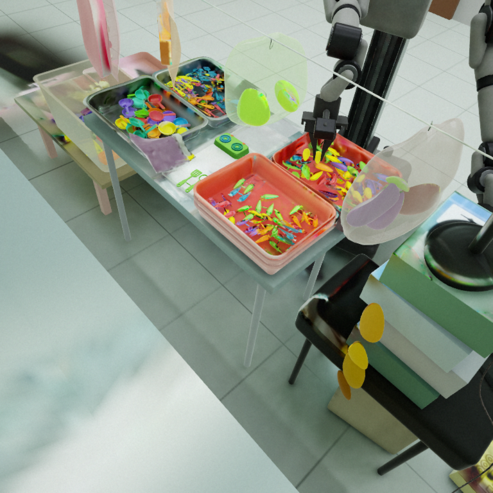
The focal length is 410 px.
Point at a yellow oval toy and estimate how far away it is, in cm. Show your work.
Location: (357, 366)
Edges: (342, 365), (365, 376)
Size in the image = √((365 - 342)² + (376 - 365)²) = 25 px
Real size ≈ 5.0 cm
Distance = focal length × real size / size in the image = 410 × 5.0 / 25 = 82.0 cm
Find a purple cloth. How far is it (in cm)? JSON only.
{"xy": [160, 153], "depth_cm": 100.3}
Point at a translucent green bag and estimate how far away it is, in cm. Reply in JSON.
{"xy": [262, 67], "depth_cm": 61.8}
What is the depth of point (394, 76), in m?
1.365
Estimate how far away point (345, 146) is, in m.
1.041
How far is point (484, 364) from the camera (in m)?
0.882
